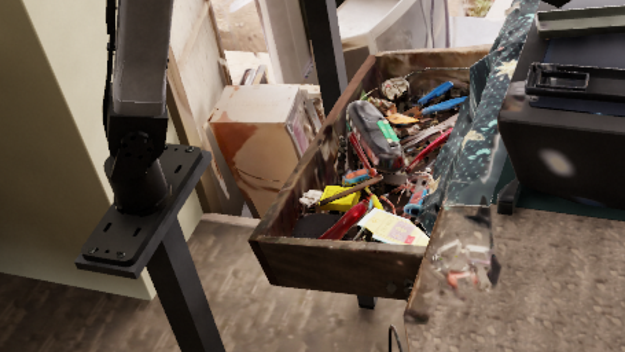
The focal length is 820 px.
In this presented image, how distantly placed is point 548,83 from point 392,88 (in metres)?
0.492

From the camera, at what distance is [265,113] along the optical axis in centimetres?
224.3

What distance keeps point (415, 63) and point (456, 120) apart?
19.2 centimetres

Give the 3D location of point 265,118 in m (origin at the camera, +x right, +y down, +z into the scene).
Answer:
(-0.127, -0.155, 2.226)

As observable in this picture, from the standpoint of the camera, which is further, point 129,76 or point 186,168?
point 186,168

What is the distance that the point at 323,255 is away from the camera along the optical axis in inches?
41.74

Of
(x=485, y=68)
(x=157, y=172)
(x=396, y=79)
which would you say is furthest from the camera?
(x=396, y=79)

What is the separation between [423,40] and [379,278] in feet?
6.088

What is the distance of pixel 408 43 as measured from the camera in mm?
2692

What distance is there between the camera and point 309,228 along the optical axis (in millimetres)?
1157

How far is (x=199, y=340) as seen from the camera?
1.122m

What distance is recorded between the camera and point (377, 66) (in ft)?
4.567

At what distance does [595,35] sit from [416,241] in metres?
0.324

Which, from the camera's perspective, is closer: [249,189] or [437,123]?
[437,123]

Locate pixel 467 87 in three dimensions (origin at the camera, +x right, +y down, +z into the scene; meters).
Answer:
(0.256, -0.146, 1.352)

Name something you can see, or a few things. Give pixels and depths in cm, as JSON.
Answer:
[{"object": "long dark gray tray", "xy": [622, 84], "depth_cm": 87.3}, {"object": "dark gray plastic housing", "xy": [359, 118], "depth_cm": 124.1}, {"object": "pale yellow packet", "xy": [393, 227], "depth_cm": 106.0}]

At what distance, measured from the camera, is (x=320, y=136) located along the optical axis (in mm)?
1253

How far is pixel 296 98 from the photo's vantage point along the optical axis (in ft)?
7.443
